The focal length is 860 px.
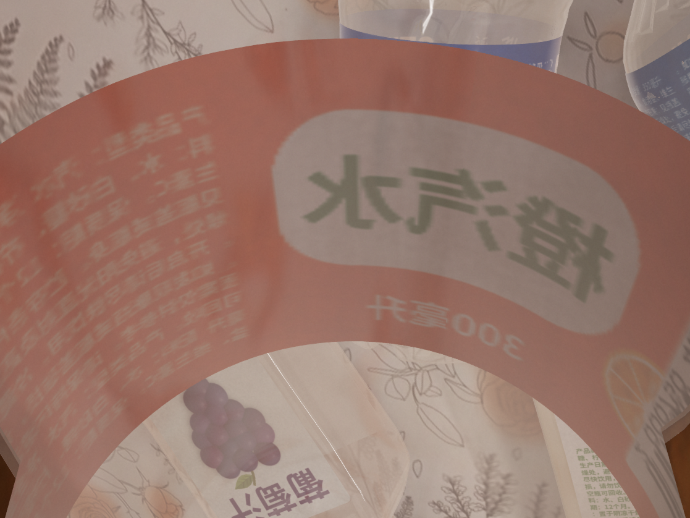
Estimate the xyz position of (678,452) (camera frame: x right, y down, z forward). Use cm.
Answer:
(2.7, 1.6, 7.1)

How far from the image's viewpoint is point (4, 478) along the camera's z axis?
0.070 meters

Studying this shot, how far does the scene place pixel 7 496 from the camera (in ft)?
0.231

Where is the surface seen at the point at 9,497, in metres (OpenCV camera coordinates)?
(-0.028, 0.020, 0.071)

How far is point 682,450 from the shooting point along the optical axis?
0.229 feet

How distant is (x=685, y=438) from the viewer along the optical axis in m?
0.069

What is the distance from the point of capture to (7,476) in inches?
2.77

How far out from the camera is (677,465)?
2.78 inches

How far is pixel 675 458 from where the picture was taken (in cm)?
7.1

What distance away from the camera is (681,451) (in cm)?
7.0

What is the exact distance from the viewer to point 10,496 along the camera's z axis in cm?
7.1
